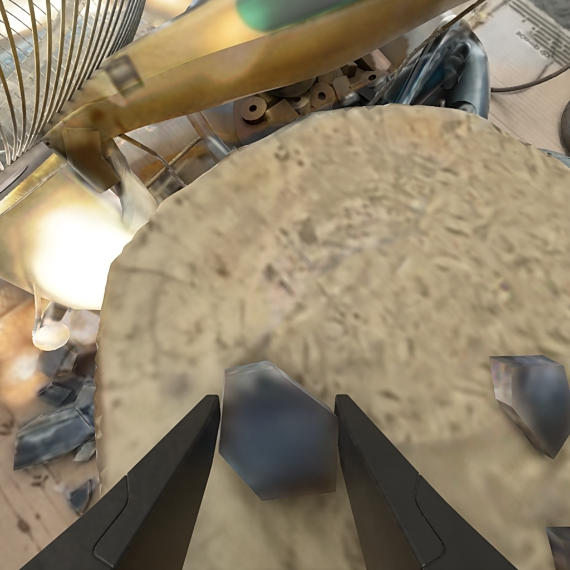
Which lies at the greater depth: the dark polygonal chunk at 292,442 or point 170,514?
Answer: The dark polygonal chunk at 292,442 is deeper.
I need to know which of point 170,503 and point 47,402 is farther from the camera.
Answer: Point 47,402 is the more distant one.
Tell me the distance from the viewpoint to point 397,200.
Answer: Approximately 15.6 cm.
